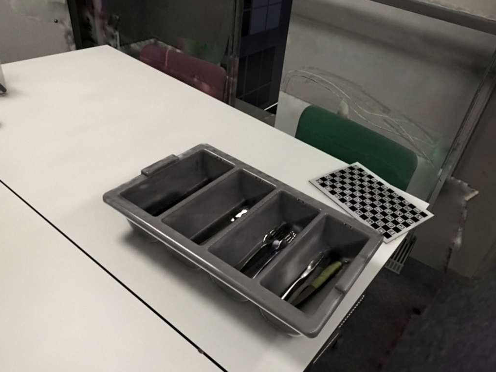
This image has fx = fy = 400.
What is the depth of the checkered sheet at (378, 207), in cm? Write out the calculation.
Physical size ~ 29.2 cm
Edges: (328, 172), (410, 229)
Size in pixels = sqrt((410 - 328)**2 + (229 - 172)**2) = 100 px
Distance = focal length * physical size / size in pixels = 400 * 29.2 / 100 = 116.8 cm
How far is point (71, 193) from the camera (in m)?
0.976
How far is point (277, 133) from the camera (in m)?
1.362
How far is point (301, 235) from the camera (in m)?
0.830
